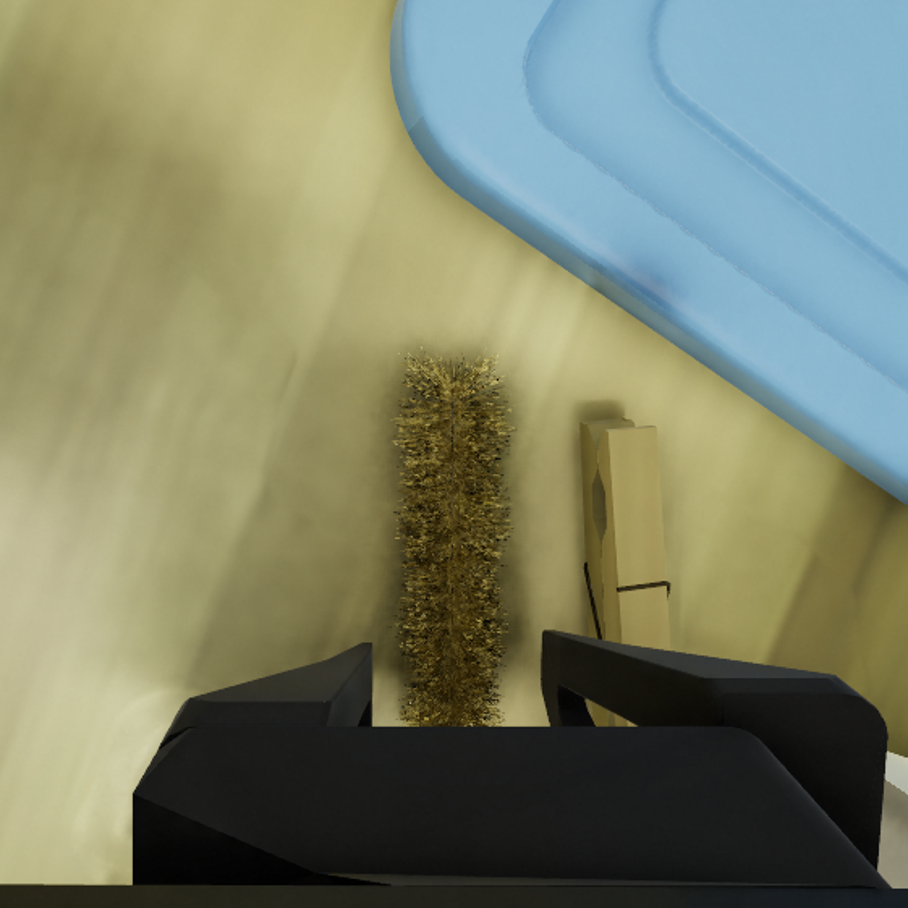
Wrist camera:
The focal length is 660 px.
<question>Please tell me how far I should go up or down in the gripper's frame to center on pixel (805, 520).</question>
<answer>27 mm up.</answer>
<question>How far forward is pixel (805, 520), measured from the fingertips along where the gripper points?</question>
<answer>About 23 mm.</answer>
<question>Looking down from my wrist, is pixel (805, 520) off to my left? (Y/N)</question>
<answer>N.</answer>
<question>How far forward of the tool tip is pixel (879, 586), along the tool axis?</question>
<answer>About 26 mm.</answer>
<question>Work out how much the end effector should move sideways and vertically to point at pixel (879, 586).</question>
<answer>117 mm right, then 8 mm up.</answer>
